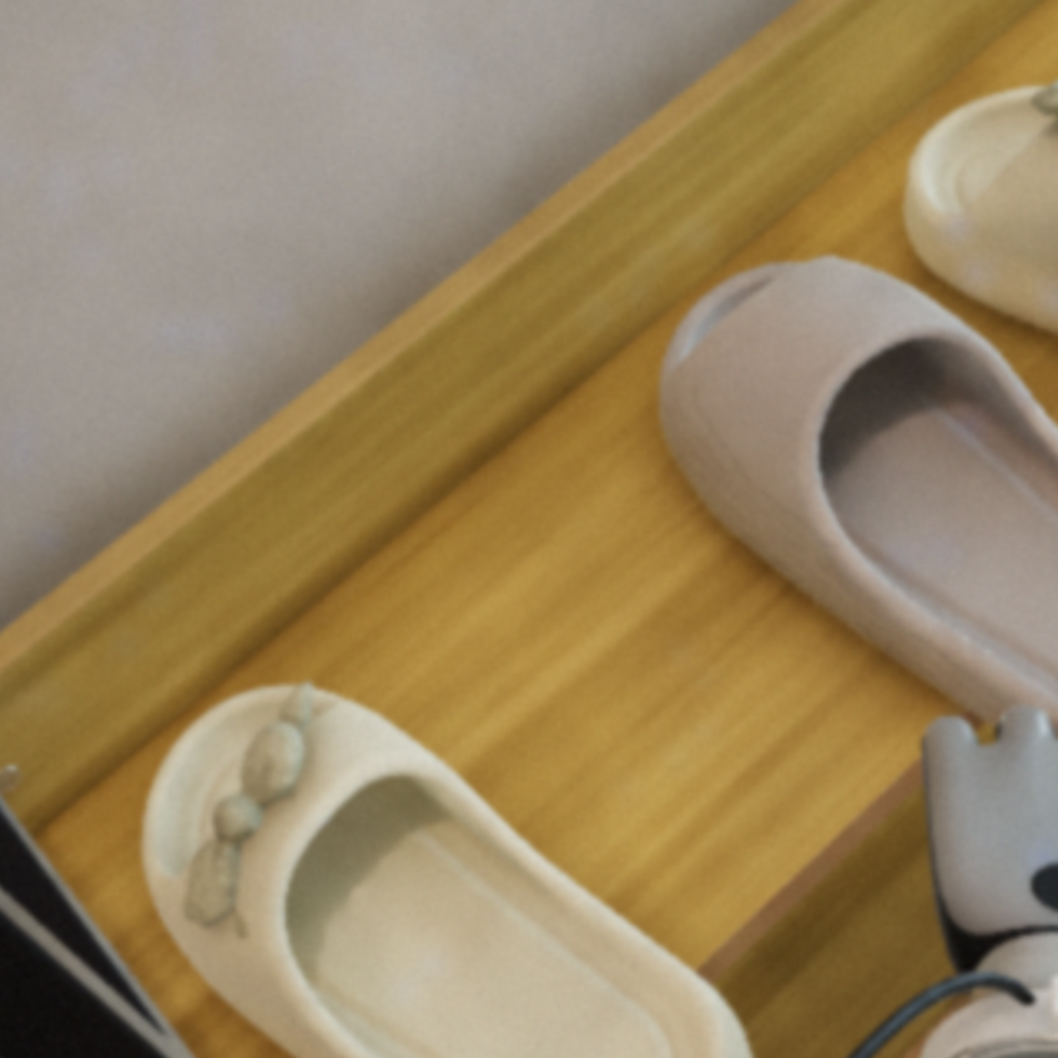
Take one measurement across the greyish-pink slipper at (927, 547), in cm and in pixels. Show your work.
Actual size ~ 10.1 cm
Opposite edges: (857, 632), (1042, 411)
Size in pixels = sqrt((1042 - 857)**2 + (632 - 411)**2) = 288 px
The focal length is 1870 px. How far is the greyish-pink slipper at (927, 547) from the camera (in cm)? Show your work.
Distance = focal length * actual size / size in pixels = 1870 * 10.1 / 288 = 65.6 cm
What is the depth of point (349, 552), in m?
0.742
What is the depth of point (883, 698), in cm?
64.8
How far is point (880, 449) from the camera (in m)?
0.692
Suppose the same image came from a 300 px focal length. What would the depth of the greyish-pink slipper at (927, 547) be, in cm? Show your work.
Distance = focal length * actual size / size in pixels = 300 * 10.1 / 288 = 10.5 cm
